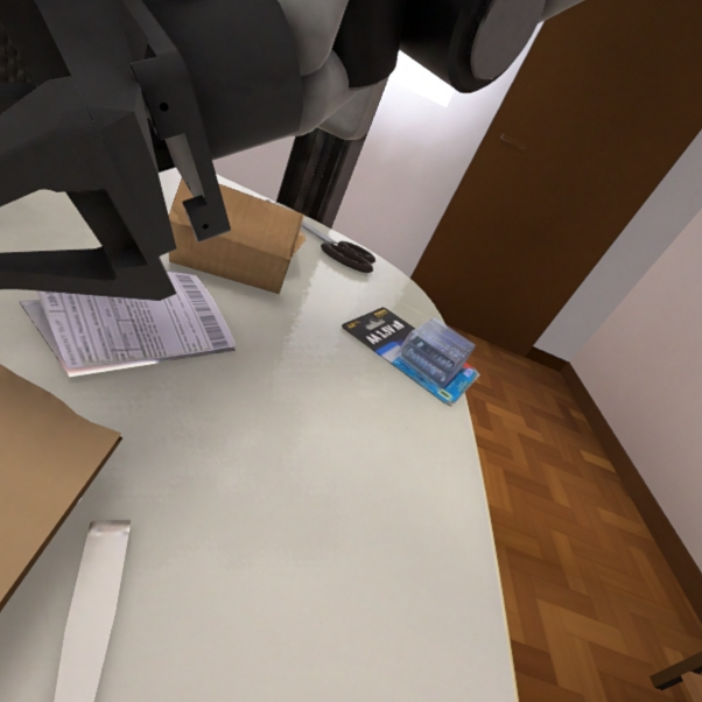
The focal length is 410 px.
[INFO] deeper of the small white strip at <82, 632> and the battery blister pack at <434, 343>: The battery blister pack
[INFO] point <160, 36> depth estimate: 109 millimeters
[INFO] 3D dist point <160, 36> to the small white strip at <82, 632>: 191 millimeters
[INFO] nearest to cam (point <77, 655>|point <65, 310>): Point <77, 655>
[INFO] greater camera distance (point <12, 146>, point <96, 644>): Point <96, 644>
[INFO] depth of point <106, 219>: 119 millimeters
